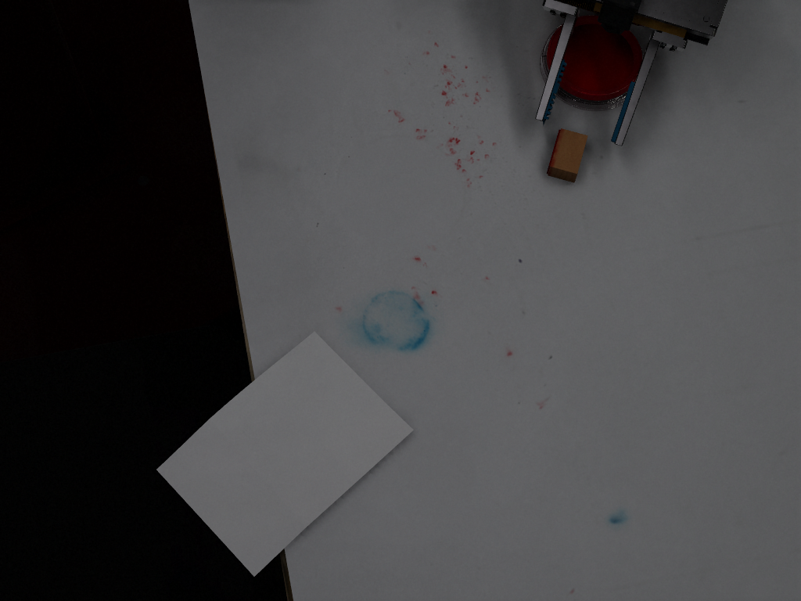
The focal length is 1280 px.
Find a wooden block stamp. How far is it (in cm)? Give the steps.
Location: (572, 150)
Endpoints: (560, 179), (573, 131)
Span in pixels = sqrt((573 - 560)**2 + (179 - 131)**2) = 50 px
Physical span ~ 3.8 cm
Distance from the camera = focal length * physical span / span in pixels = 1280 * 3.8 / 50 = 97.3 cm
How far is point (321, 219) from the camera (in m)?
0.960
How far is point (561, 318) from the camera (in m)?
0.936
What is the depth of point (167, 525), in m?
1.049
